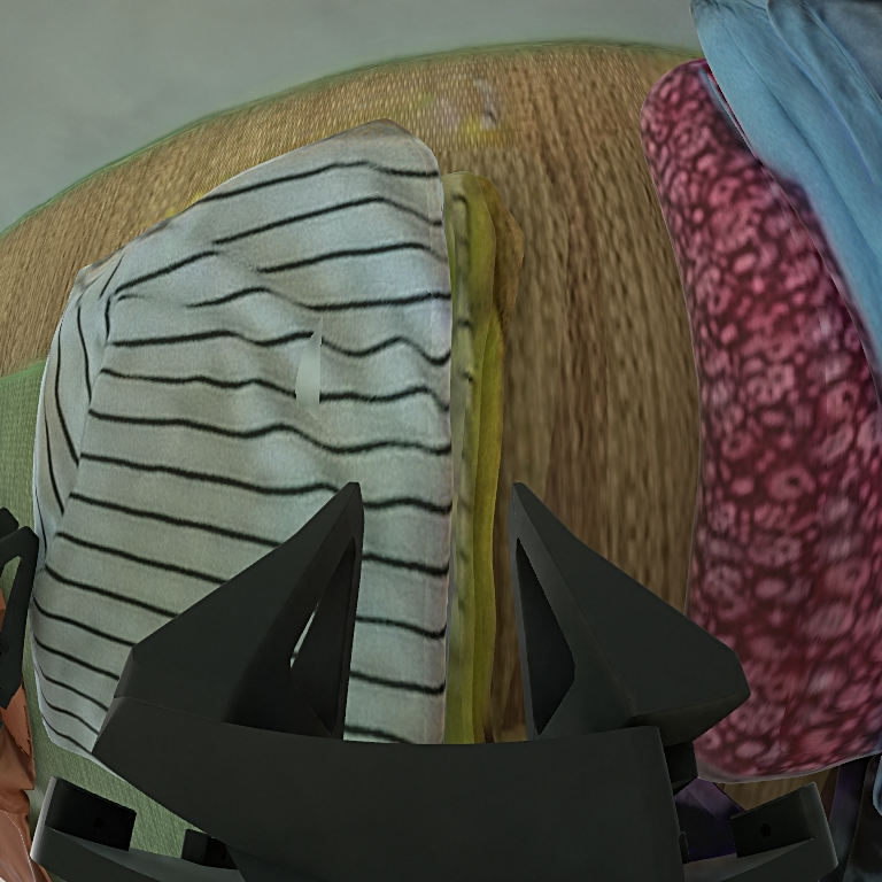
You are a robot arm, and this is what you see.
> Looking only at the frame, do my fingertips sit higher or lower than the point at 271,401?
lower
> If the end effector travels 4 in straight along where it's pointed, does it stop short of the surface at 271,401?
no
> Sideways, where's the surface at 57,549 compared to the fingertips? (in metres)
left 0.177
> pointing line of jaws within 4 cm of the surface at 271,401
no
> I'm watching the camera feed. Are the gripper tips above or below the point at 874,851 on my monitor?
above
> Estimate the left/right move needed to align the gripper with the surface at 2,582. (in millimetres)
left 383
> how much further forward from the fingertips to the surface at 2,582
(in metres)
0.039
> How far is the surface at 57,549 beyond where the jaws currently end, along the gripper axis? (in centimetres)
0.5
